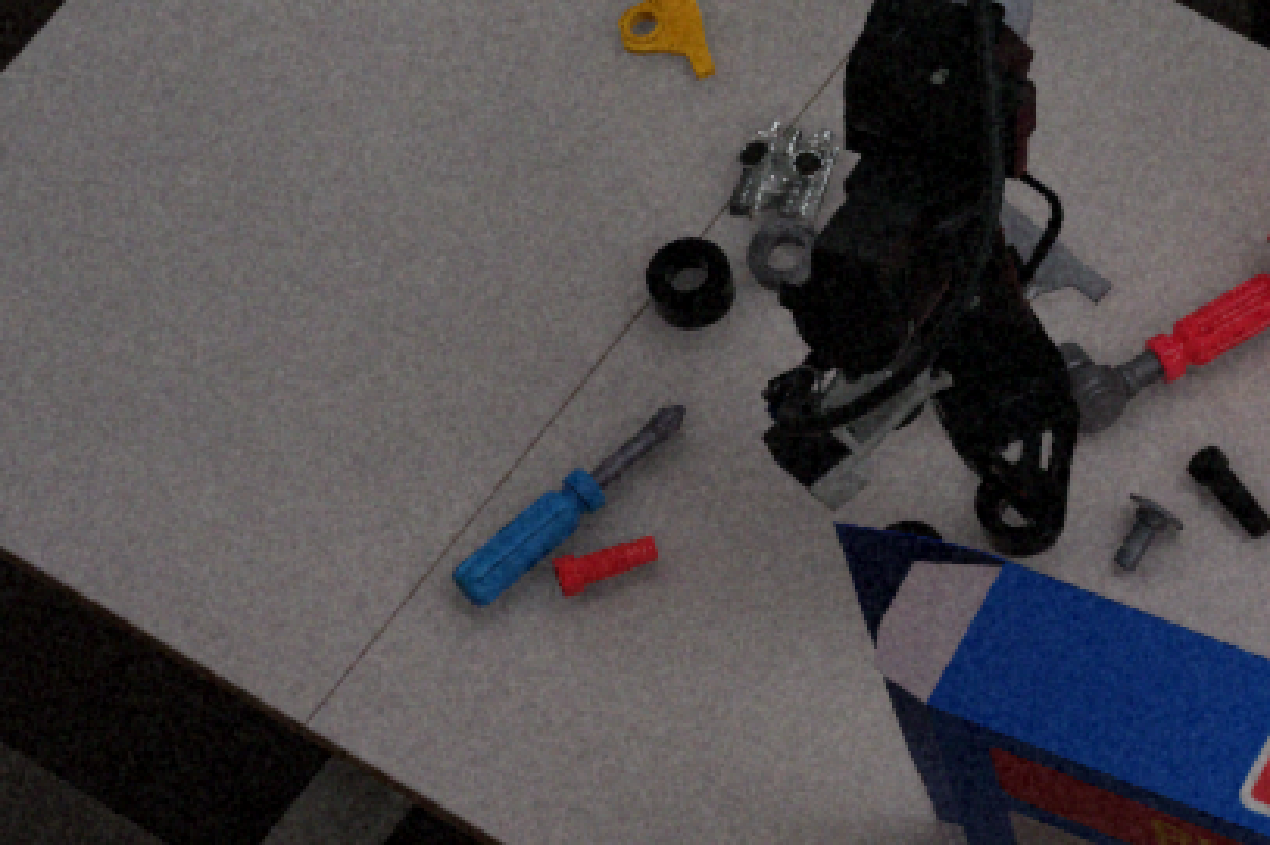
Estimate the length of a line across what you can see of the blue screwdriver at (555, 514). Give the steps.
Actual span ≈ 15.3 cm
Opposite edges: (462, 594), (682, 407)
Apparent span = √((682 - 462)² + (594 - 407)²) = 289 px
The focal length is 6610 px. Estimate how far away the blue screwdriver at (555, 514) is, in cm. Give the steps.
Distance = focal length × actual span / apparent span = 6610 × 15.3 / 289 = 349.9 cm
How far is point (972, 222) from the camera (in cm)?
317.7
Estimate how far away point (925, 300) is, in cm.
313.6
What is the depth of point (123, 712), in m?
4.270
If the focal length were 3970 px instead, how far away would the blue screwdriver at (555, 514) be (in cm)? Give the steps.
Distance = focal length × actual span / apparent span = 3970 × 15.3 / 289 = 210.2 cm
